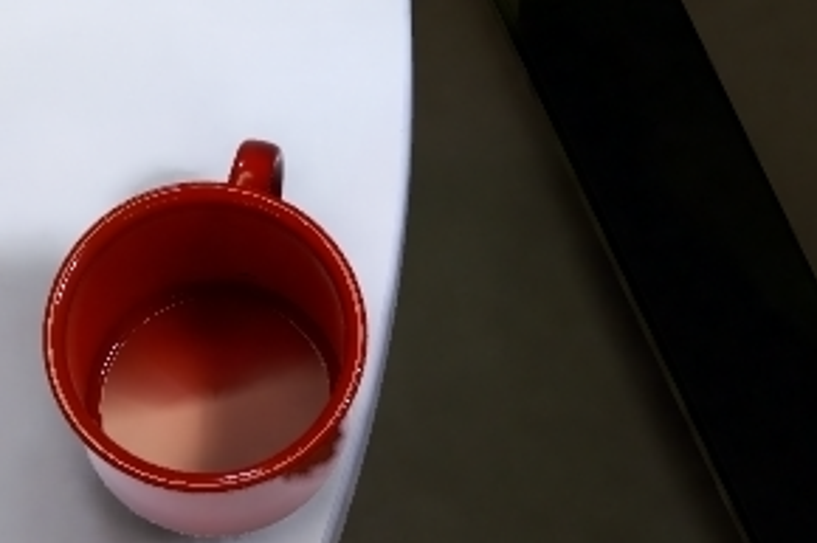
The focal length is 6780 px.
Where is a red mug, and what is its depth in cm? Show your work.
Location: (232, 336)
Opposite edges: (73, 427), (357, 282)
Size in pixels = sqrt((357 - 73)^2 + (427 - 282)^2) = 319 px
Real size ≈ 9.0 cm
Distance from the camera = focal length * real size / size in pixels = 6780 * 9.0 / 319 = 191.3 cm
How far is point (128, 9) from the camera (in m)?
2.03
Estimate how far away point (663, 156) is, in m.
2.71
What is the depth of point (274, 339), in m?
1.99
